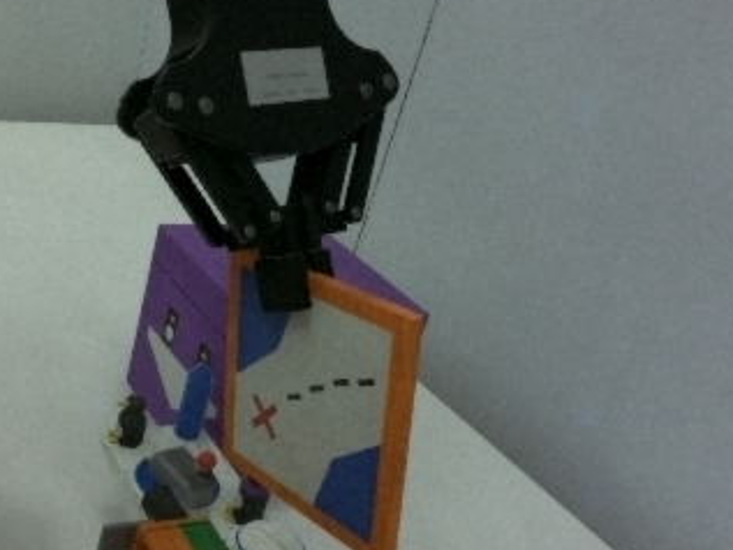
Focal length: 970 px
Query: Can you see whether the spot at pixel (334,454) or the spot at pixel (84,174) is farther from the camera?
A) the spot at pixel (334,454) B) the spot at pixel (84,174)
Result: B
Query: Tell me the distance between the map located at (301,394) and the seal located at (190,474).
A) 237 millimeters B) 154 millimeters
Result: B
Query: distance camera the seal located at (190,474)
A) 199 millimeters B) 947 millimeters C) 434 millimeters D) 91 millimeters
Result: C
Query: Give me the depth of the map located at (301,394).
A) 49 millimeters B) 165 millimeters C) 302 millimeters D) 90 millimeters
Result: C
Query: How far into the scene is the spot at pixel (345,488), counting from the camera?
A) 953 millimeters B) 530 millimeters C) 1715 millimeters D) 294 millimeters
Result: D
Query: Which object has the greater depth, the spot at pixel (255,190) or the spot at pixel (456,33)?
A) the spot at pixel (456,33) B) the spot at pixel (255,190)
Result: A
